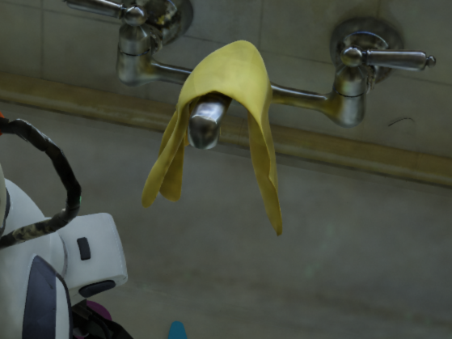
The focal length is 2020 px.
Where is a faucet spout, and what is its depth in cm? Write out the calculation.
Location: (206, 112)
Edge pixels: (190, 114), (220, 124)
Apparent size = √((220 - 190)² + (124 - 114)²) = 32 px
Real size ≈ 2.7 cm
Depth = focal length · real size / apparent size = 2020 · 2.7 / 32 = 170.4 cm
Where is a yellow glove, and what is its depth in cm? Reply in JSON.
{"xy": [254, 87], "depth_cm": 175.5}
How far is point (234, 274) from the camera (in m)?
2.039
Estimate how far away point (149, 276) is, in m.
2.061
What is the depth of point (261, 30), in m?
1.937
